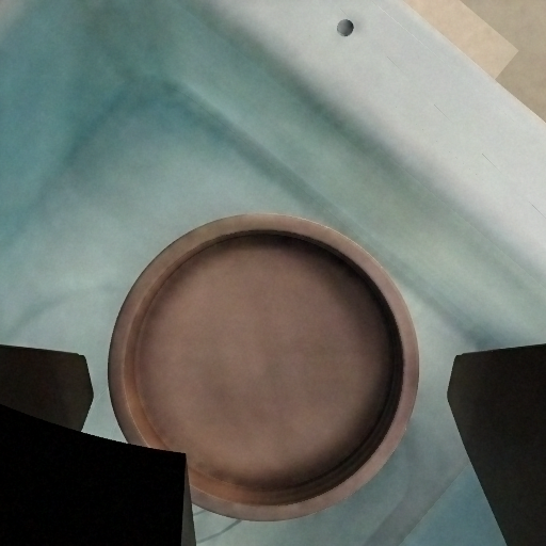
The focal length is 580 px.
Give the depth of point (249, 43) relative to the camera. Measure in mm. 126 mm
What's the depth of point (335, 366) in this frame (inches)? 5.1 in
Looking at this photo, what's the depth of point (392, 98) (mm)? 124 mm
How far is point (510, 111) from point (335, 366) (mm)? 67 mm
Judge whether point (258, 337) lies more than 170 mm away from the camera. No
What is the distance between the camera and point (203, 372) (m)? 0.130 m
